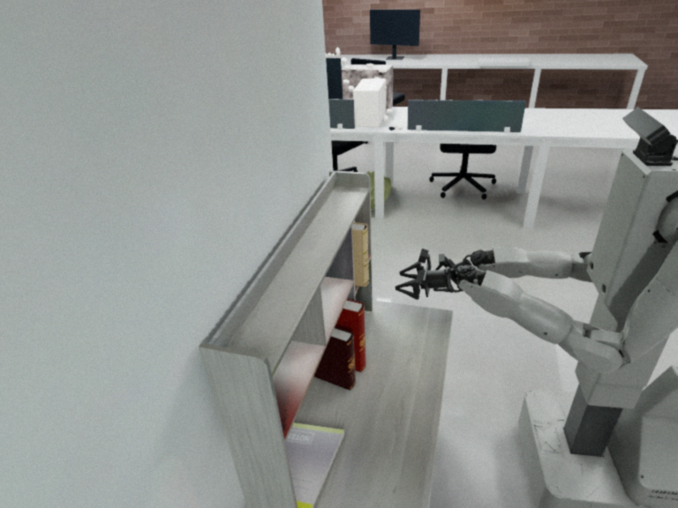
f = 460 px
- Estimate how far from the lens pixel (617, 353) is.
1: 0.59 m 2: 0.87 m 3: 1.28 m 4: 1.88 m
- 3
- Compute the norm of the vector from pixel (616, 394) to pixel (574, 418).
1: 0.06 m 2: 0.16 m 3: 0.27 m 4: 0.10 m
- 3
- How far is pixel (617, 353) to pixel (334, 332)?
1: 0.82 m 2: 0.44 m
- 1
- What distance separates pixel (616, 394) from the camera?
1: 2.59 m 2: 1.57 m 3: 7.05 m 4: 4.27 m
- 2
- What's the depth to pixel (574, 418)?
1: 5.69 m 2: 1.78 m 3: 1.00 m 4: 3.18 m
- 2
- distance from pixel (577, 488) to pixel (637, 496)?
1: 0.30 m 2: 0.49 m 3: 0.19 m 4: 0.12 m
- 3
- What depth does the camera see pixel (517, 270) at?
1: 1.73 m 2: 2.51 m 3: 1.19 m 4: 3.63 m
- 1
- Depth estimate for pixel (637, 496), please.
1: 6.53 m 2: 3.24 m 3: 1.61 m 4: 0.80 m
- 3
